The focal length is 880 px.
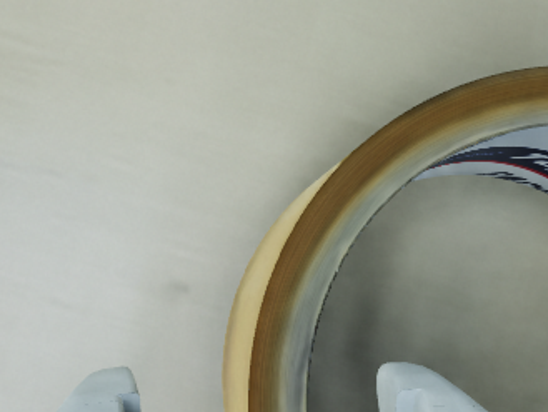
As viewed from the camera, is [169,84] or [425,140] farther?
[169,84]

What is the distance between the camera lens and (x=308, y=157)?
16.9 centimetres

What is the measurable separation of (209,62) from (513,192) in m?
0.063

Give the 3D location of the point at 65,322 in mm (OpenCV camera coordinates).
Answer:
(-38, 22, 161)

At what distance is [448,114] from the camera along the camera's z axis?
0.401 ft

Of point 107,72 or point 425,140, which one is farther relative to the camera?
point 107,72

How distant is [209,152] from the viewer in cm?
16.7

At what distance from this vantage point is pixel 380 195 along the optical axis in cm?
12.0

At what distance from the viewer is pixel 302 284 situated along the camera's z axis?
118mm

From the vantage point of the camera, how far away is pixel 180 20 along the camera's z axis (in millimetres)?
169

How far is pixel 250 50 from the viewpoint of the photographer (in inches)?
6.68

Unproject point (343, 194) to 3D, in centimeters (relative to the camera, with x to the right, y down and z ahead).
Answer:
(0.9, -0.2, 11.9)

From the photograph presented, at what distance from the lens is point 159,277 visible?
0.537 feet

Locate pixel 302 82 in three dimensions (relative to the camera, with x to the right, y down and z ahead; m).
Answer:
(0.005, -0.024, 0.170)

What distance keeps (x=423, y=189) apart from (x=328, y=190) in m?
0.056

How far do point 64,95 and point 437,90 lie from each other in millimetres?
72

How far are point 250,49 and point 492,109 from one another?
0.060 m

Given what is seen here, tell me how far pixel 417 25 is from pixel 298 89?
0.026 meters

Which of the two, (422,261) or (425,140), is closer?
(425,140)

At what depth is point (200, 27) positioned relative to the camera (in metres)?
0.169
